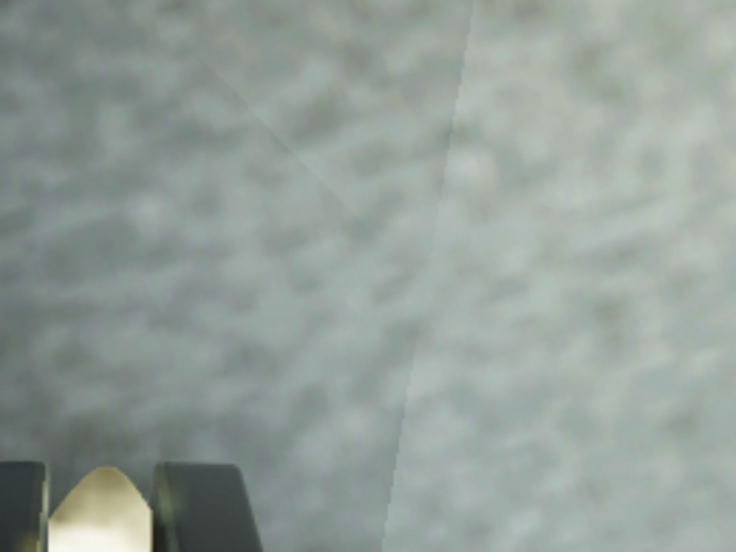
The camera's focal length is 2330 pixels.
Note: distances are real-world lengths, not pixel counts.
### Let me check the distance from the spot at pixel (179,542) to the spot at pixel (244,502).
Best guess: 1 cm.

### the depth at the spot at pixel (86,533)?
It's about 17 cm away.

### Along the viewing direction, how far away is the spot at pixel (244,502)?
Depth: 16 cm.

### Depth reading at the spot at pixel (179,542)?
Close to 15 cm.

### Tell me if the spot at pixel (80,493) is nearer to the camera than 10 cm. Write 1 for yes and 0 for no.
0

